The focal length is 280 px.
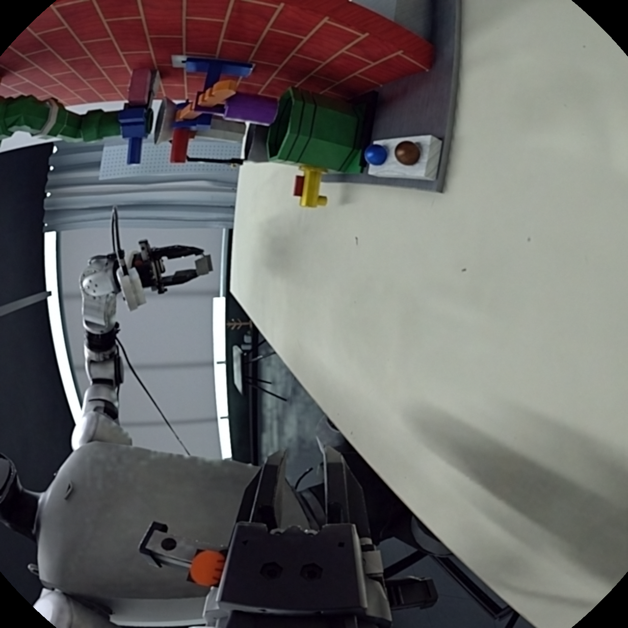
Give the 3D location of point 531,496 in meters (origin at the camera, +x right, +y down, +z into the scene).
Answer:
(0.100, 0.084, 0.082)

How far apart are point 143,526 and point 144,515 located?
0.040 ft

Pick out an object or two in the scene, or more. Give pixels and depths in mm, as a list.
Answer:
- tank [336,123]: 171 mm
- tap [302,183]: 211 mm
- pipe bend [60,126]: 108 mm
- blue connector [135,122]: 150 mm
- brown marble [406,155]: 126 mm

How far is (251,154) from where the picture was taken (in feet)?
0.755

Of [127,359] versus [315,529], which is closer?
[315,529]

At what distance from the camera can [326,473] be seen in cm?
11.0

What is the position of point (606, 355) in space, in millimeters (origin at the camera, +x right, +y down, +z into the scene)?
(108, 15, 62)

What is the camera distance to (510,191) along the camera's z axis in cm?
9.7

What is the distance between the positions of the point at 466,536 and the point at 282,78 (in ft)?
1.137

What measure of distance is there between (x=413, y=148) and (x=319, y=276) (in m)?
0.169

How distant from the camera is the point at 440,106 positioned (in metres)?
0.117

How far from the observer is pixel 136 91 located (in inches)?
5.10

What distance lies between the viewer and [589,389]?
2.65 inches

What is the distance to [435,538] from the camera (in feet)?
0.685

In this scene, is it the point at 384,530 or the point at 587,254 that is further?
the point at 384,530

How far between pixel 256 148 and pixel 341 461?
25.4 centimetres

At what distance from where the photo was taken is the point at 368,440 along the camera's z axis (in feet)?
0.670

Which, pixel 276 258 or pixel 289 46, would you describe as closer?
pixel 289 46
